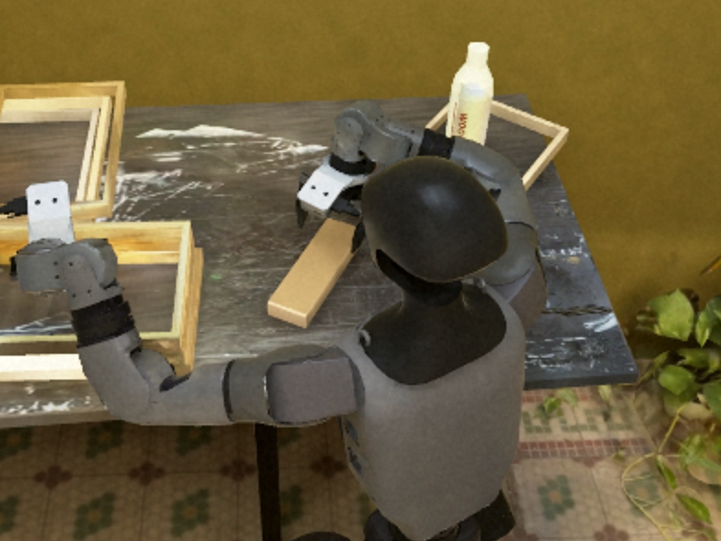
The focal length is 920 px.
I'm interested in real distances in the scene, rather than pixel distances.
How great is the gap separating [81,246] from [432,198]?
38.3cm

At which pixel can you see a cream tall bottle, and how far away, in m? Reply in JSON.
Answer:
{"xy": [474, 90], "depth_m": 1.365}

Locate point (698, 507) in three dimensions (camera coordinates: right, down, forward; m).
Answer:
(0.743, 0.521, 2.032)

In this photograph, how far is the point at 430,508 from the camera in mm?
1056

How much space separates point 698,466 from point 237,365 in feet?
4.79

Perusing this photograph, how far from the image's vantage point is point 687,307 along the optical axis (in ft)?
6.72

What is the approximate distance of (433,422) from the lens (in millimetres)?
960

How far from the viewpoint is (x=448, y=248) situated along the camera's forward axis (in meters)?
0.80

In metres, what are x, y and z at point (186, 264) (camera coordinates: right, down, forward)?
(-0.237, -0.007, 1.242)

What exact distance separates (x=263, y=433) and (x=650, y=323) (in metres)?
0.94

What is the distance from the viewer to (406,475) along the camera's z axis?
3.257ft

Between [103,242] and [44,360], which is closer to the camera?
[103,242]

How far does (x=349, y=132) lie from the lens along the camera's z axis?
116.8 cm

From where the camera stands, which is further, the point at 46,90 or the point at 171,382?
the point at 46,90

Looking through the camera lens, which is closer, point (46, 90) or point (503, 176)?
point (503, 176)

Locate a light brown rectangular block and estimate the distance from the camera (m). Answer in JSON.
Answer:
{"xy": [338, 239], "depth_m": 1.357}

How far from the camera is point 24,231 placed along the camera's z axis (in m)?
1.29

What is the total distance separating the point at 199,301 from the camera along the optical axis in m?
1.29

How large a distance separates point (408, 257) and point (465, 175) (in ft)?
0.31
